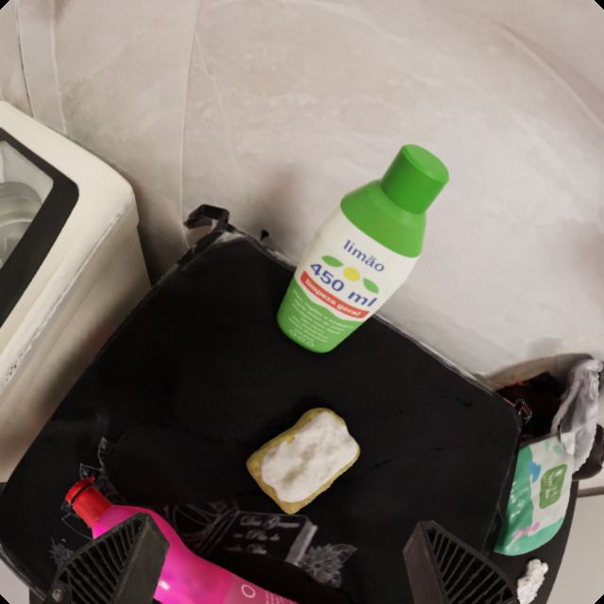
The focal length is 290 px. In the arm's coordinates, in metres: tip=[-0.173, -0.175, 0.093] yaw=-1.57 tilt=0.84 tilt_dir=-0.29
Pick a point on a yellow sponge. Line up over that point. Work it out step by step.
Yellow sponge: at (303, 447)
Going straight down, the gripper lands at: (250, 471)
Offset right in the image ≈ 0.043 m
Offset up in the image ≈ 0.023 m
Image right, in the arm's axes = (cos(yaw), sin(yaw)) = (cos(-1.57), sin(-1.57)) = (0.001, -1.000)
Image up, in the arm's axes = (-sin(yaw), cos(yaw)) = (1.000, 0.001)
Move = offset right × image right + offset up × image up = 0.043 × (0.001, -1.000) + 0.023 × (1.000, 0.001) = (0.023, -0.043) m
New position = tip + move = (-0.173, -0.175) + (0.023, -0.043) = (-0.150, -0.218) m
Length of the move = √(0.023² + (-0.043)²) = 0.049 m
Already lined up (within 0.02 m)? 0.049 ≥ 0.02, so no
